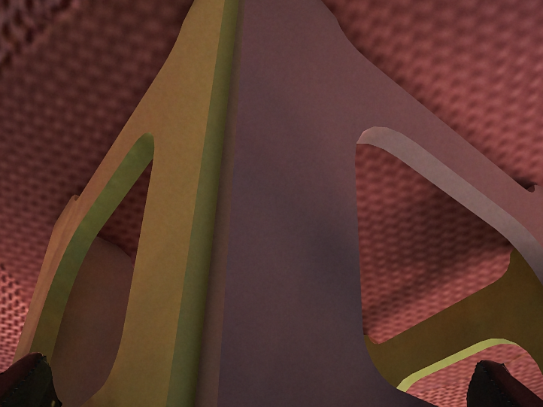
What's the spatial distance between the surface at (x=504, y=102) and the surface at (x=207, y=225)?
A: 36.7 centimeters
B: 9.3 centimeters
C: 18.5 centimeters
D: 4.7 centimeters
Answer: C
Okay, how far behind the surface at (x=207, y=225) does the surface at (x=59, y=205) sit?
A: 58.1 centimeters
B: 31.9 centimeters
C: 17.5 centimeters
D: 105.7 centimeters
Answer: C
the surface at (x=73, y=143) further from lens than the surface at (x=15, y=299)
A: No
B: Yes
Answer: A
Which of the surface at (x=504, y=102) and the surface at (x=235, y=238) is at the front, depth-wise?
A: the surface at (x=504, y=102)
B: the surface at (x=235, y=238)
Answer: B
